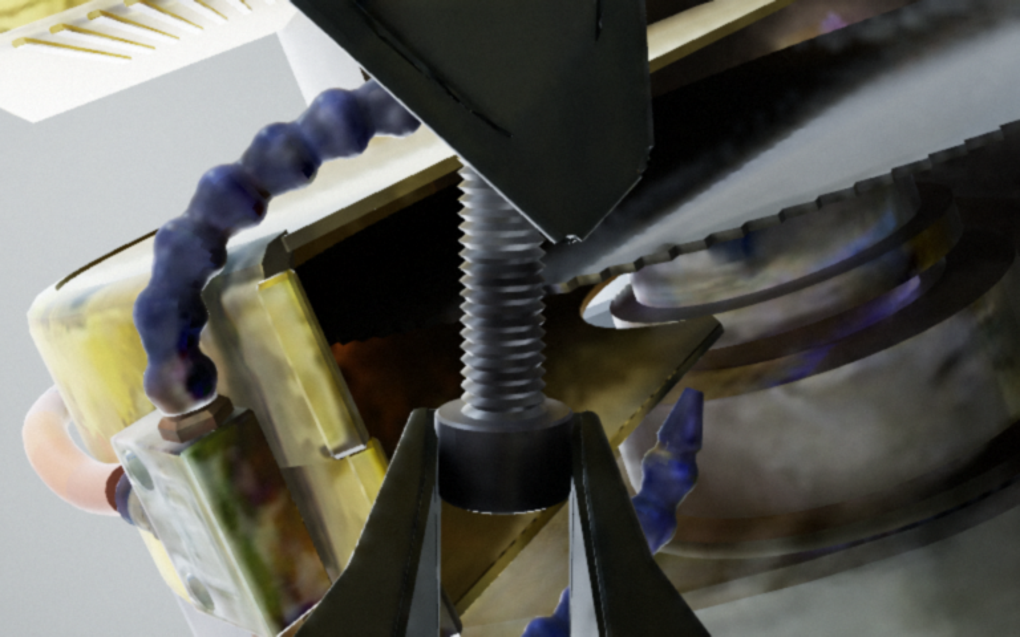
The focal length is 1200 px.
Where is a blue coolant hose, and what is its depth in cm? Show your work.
Location: (670, 459)
Edge pixels: (643, 458), (696, 481)
Apparent size = √((696 − 643)² + (481 − 458)²) = 58 px
Physical size ≈ 1.6 cm
Distance = focal length × physical size / apparent size = 1200 × 1.6 / 58 = 33.1 cm
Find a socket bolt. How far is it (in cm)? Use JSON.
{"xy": [515, 431], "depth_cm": 13.0}
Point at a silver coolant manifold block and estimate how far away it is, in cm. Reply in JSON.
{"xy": [247, 520], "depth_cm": 26.7}
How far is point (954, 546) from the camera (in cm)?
40.4
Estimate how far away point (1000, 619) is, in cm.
41.0
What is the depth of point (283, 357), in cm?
26.1
